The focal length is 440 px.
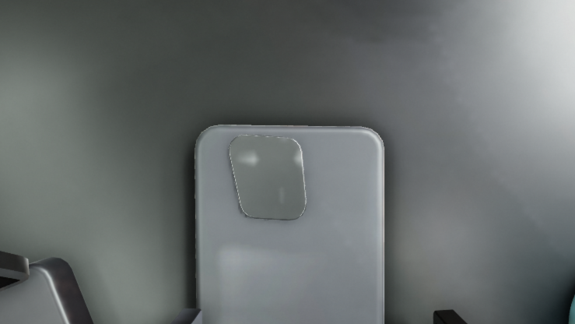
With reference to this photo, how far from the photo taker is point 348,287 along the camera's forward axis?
166 mm

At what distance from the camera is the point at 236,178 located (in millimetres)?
167

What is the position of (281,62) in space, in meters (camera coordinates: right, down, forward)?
(-0.002, -0.040, 0.179)

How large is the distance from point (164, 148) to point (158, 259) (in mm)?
45

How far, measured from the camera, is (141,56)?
0.595ft

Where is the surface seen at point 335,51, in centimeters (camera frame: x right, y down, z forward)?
(2.0, -4.5, 17.8)

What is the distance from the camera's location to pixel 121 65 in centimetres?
18.2

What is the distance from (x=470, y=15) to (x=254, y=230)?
0.123 meters

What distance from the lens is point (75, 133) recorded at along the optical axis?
0.598ft

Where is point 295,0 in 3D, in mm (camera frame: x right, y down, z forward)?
(3, -66, 179)

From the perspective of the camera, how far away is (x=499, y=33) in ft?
0.573

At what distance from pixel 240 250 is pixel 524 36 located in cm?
14.3

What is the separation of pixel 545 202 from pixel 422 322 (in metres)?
0.070

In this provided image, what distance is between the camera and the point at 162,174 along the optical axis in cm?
18.0

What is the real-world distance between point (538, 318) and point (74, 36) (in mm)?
220

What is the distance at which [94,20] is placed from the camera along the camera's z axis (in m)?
0.182

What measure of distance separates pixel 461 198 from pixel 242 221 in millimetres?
89

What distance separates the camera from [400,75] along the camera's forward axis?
176 millimetres
